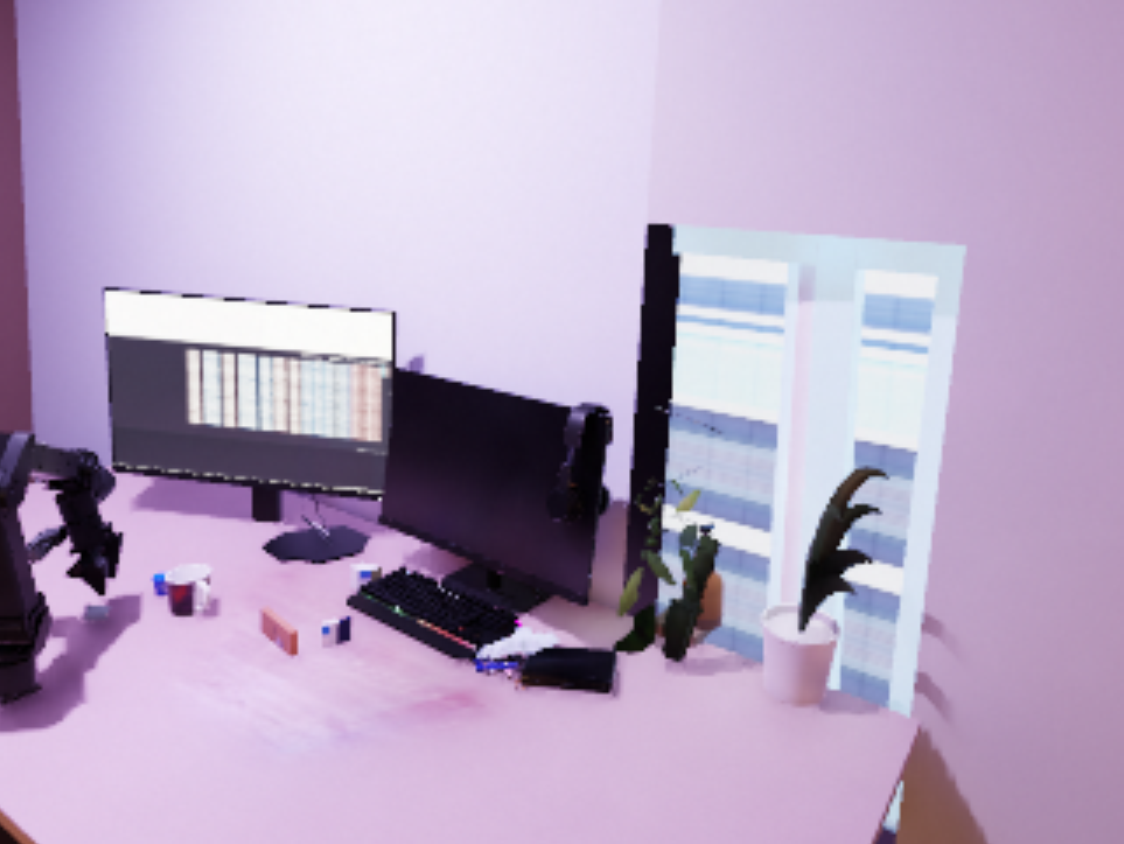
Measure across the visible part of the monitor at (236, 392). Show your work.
Real size ~ 72.2 cm
Opposite edges: (108, 382), (391, 406)
Size in the image = sqrt((391 - 108)**2 + (406 - 382)**2) = 284 px
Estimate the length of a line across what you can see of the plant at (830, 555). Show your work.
Real size ~ 44.5 cm
Opposite edges: (777, 700), (863, 466)
Size in the image = sqrt((863 - 777)**2 + (700 - 466)**2) = 249 px
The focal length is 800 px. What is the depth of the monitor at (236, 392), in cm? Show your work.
Distance = focal length * real size / size in the image = 800 * 72.2 / 284 = 203.4 cm
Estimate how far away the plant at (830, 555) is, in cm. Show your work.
Distance = focal length * real size / size in the image = 800 * 44.5 / 249 = 143.0 cm
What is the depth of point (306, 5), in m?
2.027
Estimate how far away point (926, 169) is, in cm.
129.8
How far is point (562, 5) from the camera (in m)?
1.632
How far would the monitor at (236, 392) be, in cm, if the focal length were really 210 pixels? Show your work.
Distance = focal length * real size / size in the image = 210 * 72.2 / 284 = 53.4 cm
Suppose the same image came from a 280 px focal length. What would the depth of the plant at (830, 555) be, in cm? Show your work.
Distance = focal length * real size / size in the image = 280 * 44.5 / 249 = 50.0 cm
